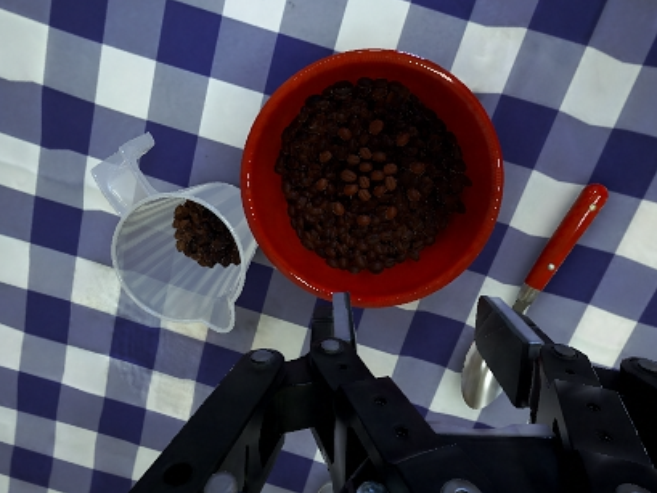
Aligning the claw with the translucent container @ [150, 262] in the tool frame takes 15.4 centimetres to the left and 2.5 centimetres down.
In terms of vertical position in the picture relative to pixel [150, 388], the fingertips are further up.
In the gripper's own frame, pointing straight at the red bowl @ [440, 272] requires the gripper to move down.
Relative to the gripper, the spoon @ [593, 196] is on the right.
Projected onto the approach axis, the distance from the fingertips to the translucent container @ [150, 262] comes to 12.4 centimetres.
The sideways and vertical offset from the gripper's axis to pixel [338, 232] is 2.4 centimetres to the left and 1.0 centimetres down.
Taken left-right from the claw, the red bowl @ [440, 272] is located 4.3 centimetres to the right.
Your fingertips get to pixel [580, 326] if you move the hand 16.8 centimetres to the right, 8.9 centimetres down and 15.9 centimetres forward.
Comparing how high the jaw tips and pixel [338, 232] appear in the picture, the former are lower.
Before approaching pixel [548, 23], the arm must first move 11.4 centimetres to the right and 13.2 centimetres up.
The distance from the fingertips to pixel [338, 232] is 15.4 centimetres.
